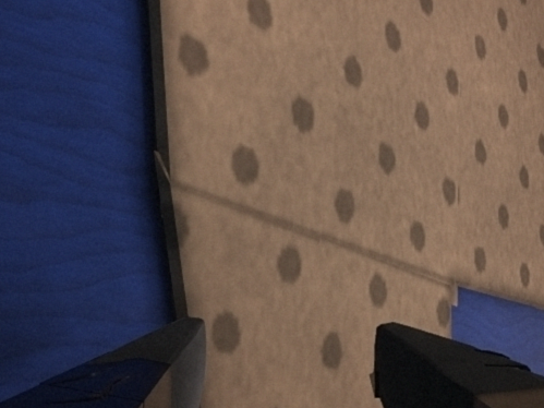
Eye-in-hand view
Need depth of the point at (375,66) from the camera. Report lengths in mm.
Approximately 203 mm
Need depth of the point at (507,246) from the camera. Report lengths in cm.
Approximately 25.8 cm
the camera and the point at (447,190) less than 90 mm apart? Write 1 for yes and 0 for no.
0
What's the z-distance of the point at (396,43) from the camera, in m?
Approximately 0.213 m
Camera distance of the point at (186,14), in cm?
Approximately 15.0 cm
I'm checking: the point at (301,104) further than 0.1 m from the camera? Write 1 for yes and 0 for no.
1
